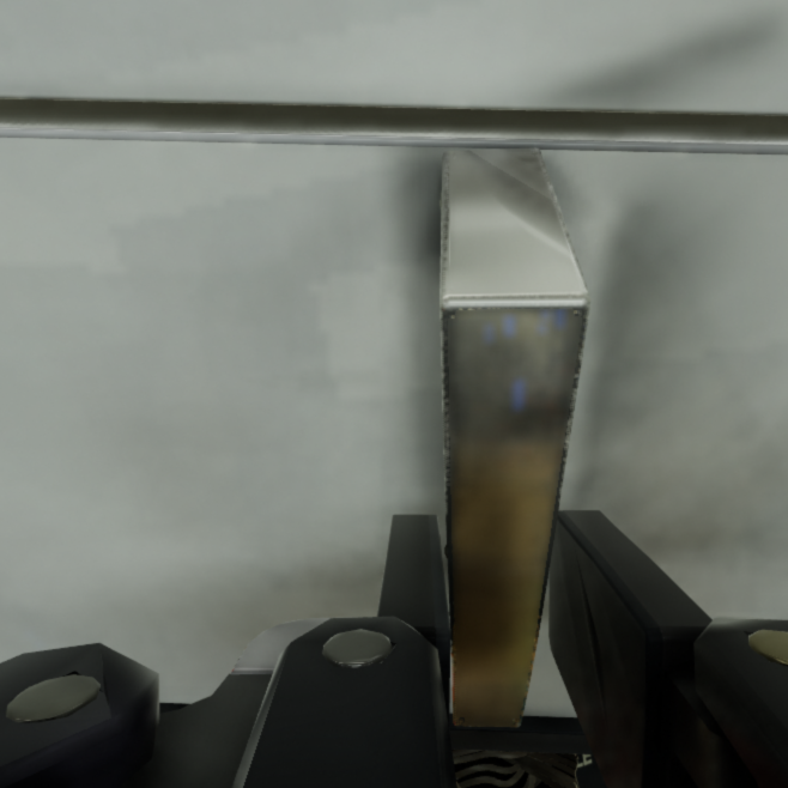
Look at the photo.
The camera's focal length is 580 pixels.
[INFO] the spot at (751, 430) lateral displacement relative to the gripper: right by 0.043 metres
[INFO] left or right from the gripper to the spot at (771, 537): right
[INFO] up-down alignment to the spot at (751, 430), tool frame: up by 0.021 metres
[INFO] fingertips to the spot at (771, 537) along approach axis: 0.026 metres
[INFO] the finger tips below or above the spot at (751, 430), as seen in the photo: below
